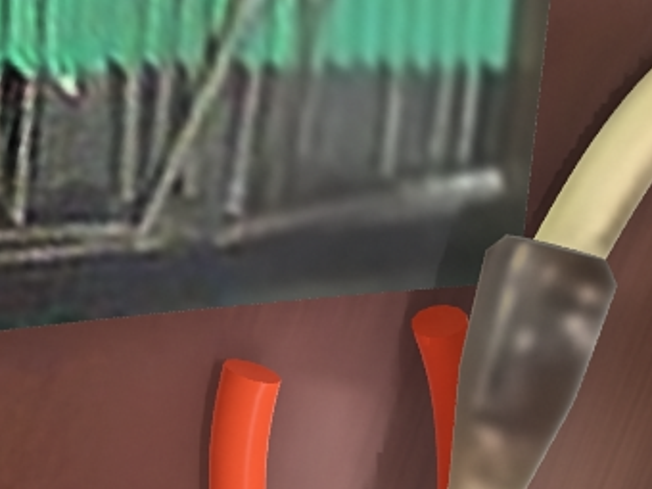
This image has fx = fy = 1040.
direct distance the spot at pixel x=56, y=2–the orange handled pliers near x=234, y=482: 7.4 centimeters.
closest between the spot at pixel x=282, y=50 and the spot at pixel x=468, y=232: The spot at pixel x=282, y=50.
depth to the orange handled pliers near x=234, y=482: 15.6 centimeters.
